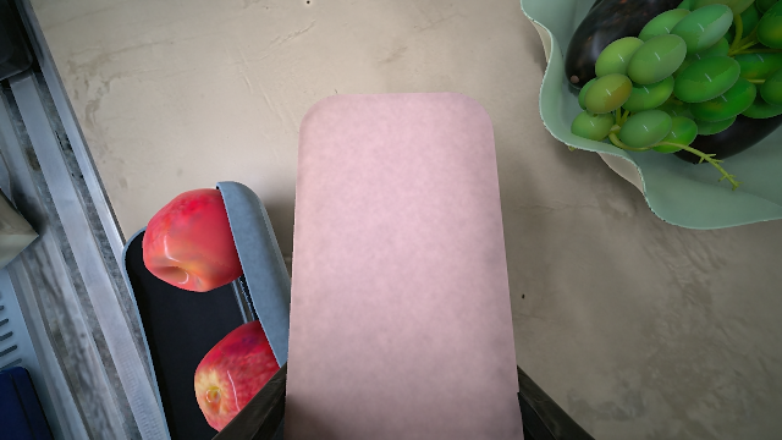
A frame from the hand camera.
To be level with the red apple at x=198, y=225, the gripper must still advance 5.3 cm.
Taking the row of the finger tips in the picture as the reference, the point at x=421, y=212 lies above it.
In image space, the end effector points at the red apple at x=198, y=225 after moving up.
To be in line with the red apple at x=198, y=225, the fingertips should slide 10.4 cm to the left.
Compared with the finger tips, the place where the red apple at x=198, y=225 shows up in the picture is higher.
